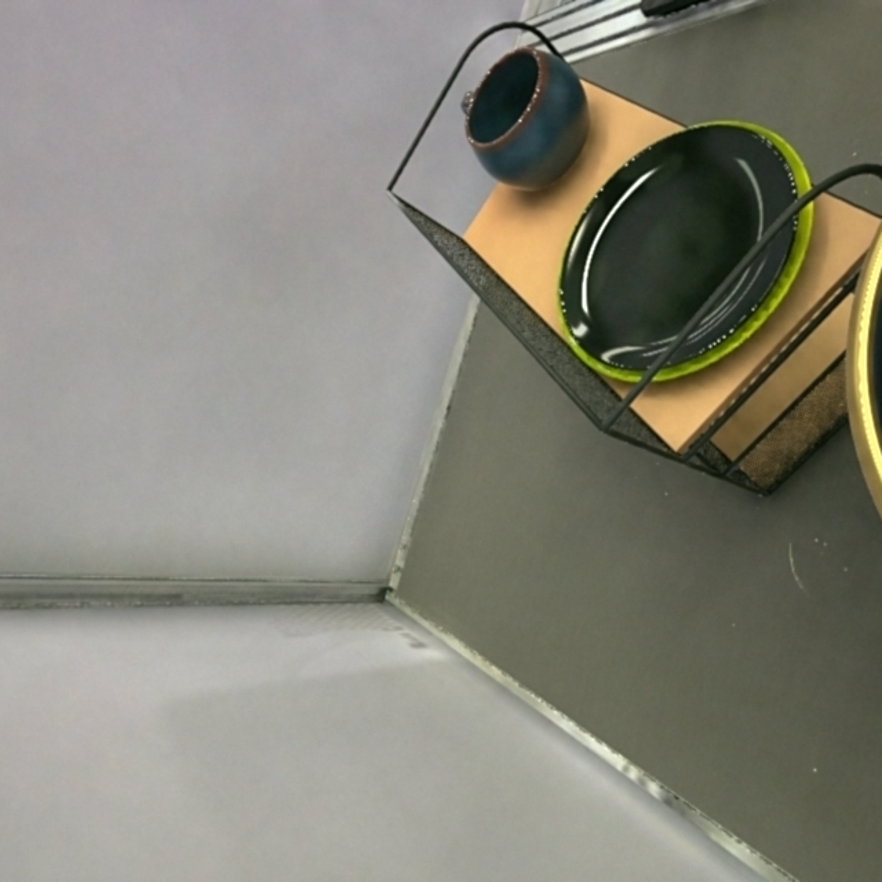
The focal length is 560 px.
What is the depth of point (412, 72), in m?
0.688
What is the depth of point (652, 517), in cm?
50.7
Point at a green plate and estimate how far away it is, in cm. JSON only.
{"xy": [709, 359], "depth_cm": 30.1}
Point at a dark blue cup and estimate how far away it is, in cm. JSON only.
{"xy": [534, 99], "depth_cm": 36.9}
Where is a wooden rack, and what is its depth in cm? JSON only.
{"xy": [797, 370], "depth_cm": 43.7}
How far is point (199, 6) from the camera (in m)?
0.525
